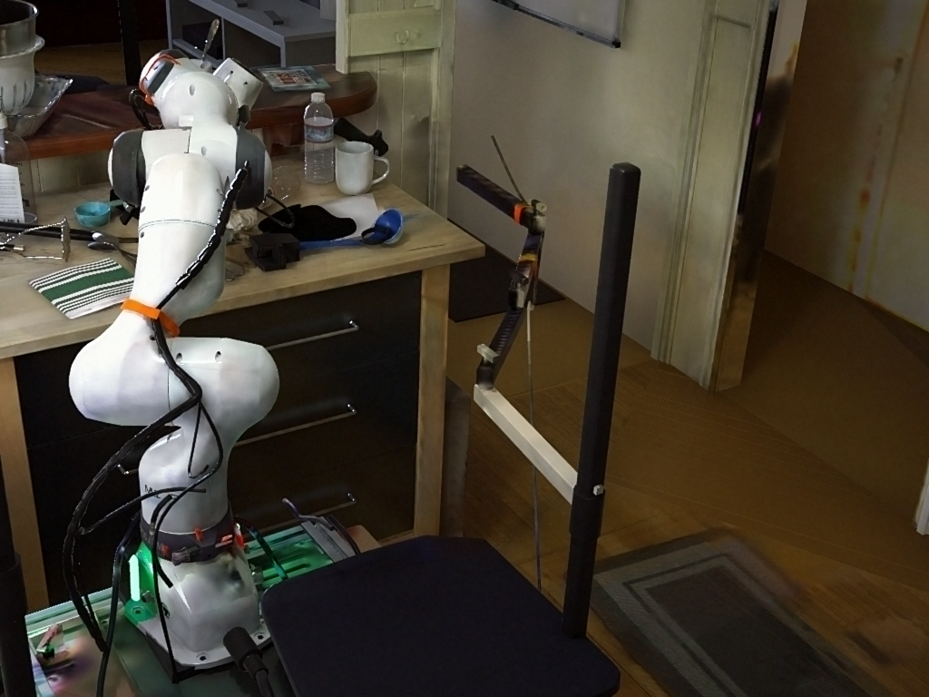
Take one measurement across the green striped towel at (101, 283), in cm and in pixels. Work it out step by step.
True size: about 15.9 cm
Edges: (48, 300), (132, 274)
Size in the image = sqrt((132 - 48)^2 + (300 - 274)^2) = 88 px
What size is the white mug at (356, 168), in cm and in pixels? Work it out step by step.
True size: about 11.7 cm
Edges: (335, 168), (389, 168)
Size in the image = 389 - 335 = 54 px
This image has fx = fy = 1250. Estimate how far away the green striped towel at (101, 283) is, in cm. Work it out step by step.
Distance = focal length * true size / size in the image = 1250 * 15.9 / 88 = 225.9 cm
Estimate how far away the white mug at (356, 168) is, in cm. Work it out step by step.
Distance = focal length * true size / size in the image = 1250 * 11.7 / 54 = 270.8 cm
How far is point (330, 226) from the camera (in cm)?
254.7
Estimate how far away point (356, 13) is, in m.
2.941
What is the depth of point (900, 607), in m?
3.005
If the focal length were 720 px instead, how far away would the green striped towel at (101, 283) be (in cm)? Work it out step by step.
Distance = focal length * true size / size in the image = 720 * 15.9 / 88 = 130.1 cm
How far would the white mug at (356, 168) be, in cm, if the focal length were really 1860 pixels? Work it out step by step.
Distance = focal length * true size / size in the image = 1860 * 11.7 / 54 = 403.0 cm
